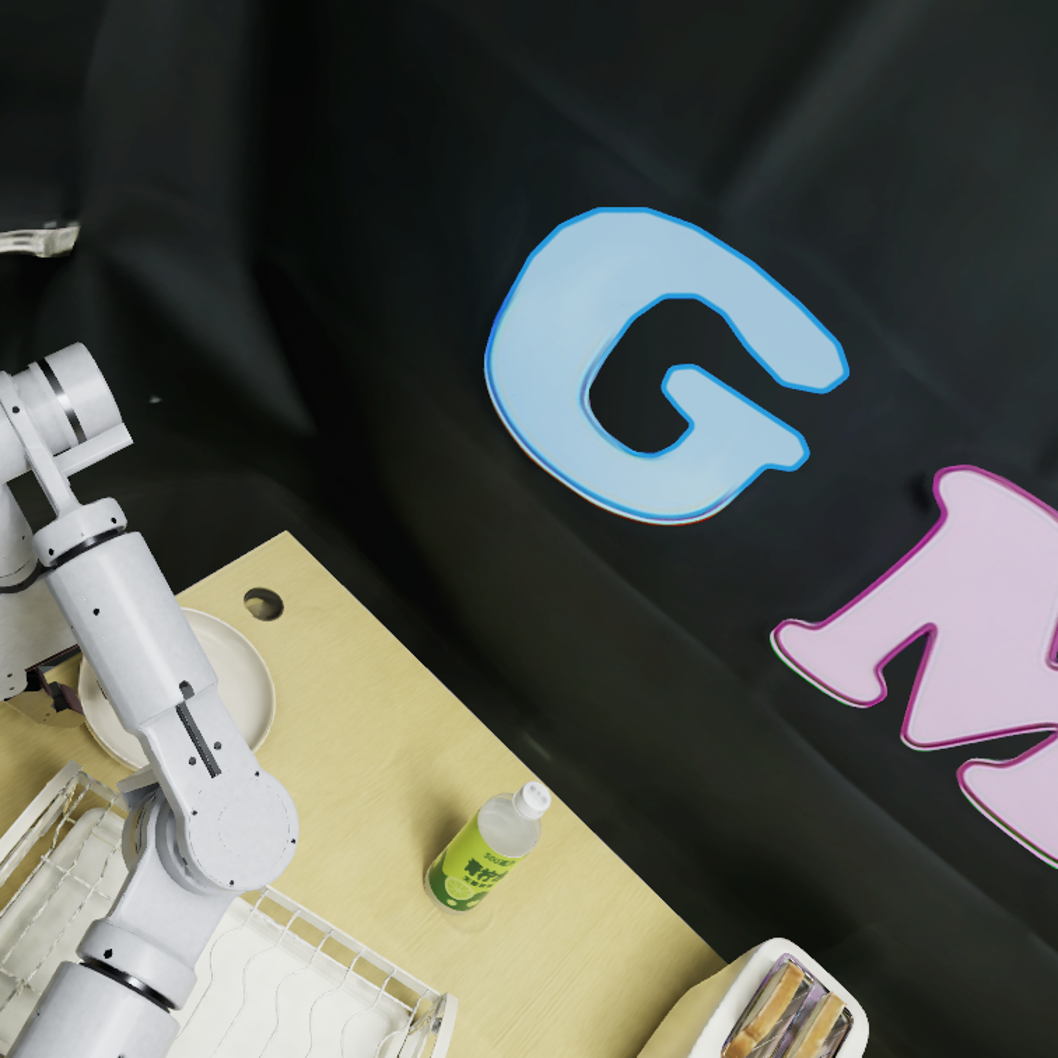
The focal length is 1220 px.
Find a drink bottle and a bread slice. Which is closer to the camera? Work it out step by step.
Drink bottle: at (461, 871), depth ≈ 121.8 cm
Bread slice: at (757, 1022), depth ≈ 108.4 cm
Depths: 108.4 < 121.8
Closer: bread slice
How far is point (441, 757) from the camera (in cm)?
140.0
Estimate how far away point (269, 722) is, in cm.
131.2
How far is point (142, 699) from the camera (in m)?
0.808
